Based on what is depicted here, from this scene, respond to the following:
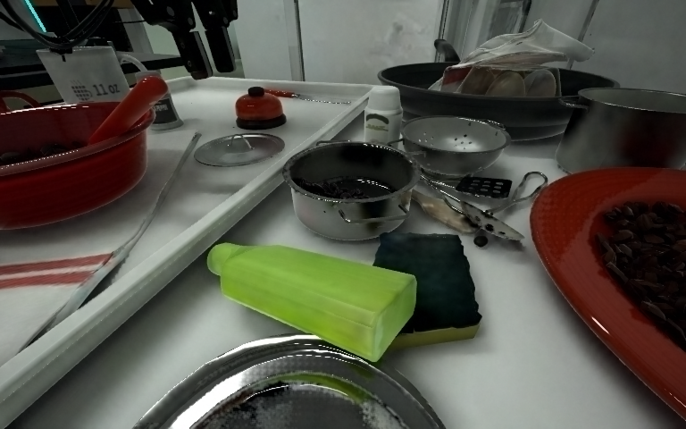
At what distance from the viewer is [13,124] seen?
0.241m

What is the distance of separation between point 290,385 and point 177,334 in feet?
0.266

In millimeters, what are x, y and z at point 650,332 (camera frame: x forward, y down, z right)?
(113, 49, 126)

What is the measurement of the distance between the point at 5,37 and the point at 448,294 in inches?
32.29

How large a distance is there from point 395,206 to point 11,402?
0.189 metres

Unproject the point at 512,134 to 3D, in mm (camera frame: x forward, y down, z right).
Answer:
(323, -94, 200)

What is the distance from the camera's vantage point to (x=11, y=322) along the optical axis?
0.121m

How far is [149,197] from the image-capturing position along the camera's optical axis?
22.3 centimetres

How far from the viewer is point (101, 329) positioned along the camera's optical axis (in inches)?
4.91

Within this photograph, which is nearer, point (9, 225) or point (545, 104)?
point (9, 225)

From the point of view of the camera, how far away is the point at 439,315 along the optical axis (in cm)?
12.4

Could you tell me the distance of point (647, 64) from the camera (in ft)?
1.604

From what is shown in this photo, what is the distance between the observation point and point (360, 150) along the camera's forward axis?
24.3 centimetres

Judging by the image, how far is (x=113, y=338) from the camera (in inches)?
5.29

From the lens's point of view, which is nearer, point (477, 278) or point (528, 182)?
point (477, 278)

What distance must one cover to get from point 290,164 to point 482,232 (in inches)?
5.88

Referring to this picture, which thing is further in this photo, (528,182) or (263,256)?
(528,182)

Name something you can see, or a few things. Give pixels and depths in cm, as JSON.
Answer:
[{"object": "white towel", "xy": [495, 50], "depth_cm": 33.5}, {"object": "orange dome", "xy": [248, 110], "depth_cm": 36.4}, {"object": "steel pot", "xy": [340, 218], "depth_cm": 17.5}]
